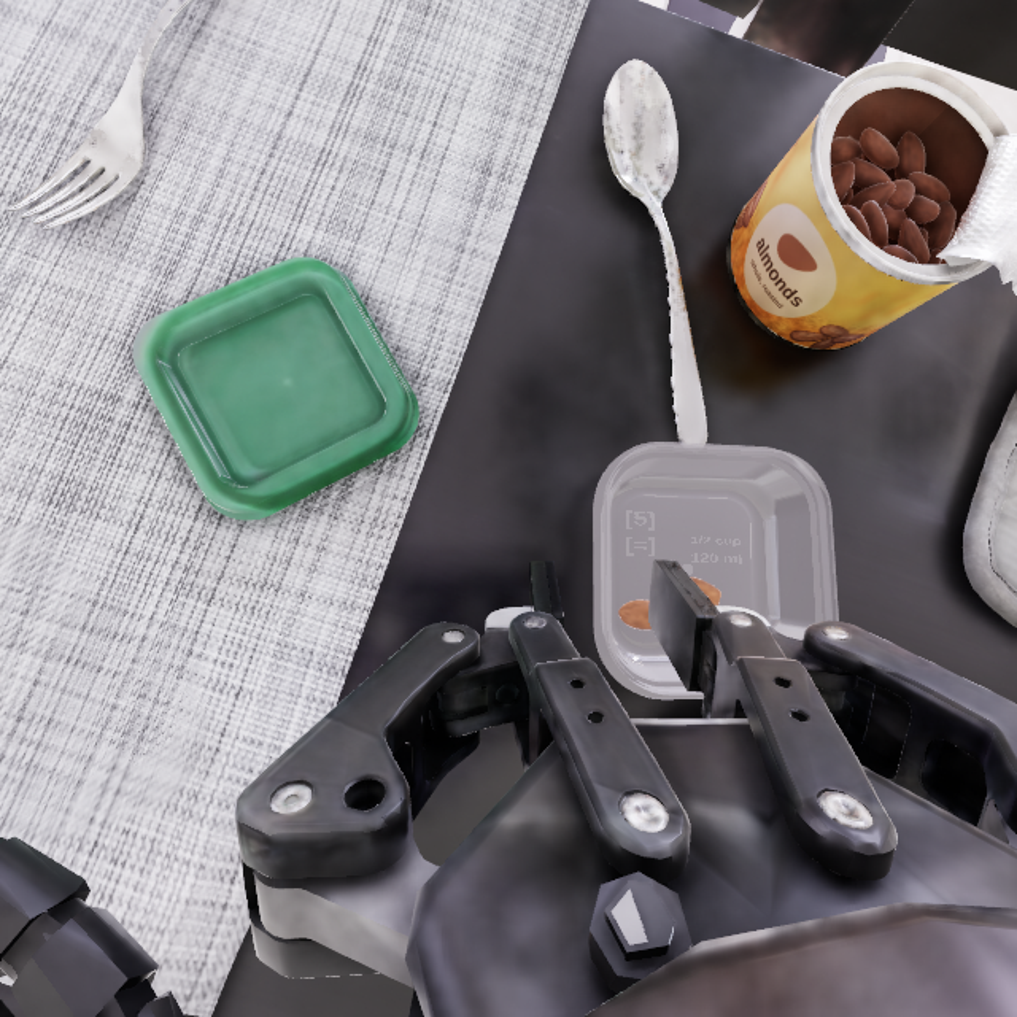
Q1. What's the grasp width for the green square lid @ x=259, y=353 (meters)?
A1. About 0.087 meters, judging by the image.

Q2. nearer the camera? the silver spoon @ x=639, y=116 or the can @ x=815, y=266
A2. the can

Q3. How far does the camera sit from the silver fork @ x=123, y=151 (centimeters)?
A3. 22.4 centimeters.

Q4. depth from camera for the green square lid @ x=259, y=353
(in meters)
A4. About 0.219 meters from the camera.

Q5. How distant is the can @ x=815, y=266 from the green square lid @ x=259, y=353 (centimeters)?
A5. Approximately 21.7 centimeters.

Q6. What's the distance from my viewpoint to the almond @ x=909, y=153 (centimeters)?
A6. Roughly 22.5 centimeters from the viewpoint.

